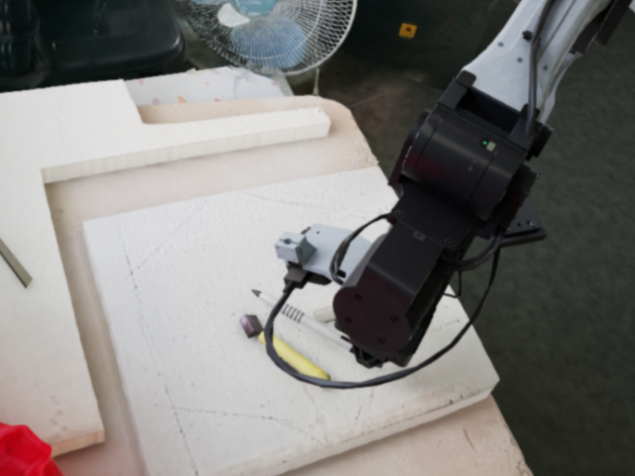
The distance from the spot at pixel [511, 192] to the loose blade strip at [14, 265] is 47.6 cm.
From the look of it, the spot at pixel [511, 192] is 49.3 cm from the camera.
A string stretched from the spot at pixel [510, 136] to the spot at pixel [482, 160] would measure 2.7 cm.
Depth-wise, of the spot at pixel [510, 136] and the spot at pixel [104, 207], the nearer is the spot at pixel [510, 136].
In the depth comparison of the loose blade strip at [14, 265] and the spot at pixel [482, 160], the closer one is the spot at pixel [482, 160].
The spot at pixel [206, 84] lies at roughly 101.7 cm from the camera.
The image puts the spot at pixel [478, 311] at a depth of 54.2 cm.
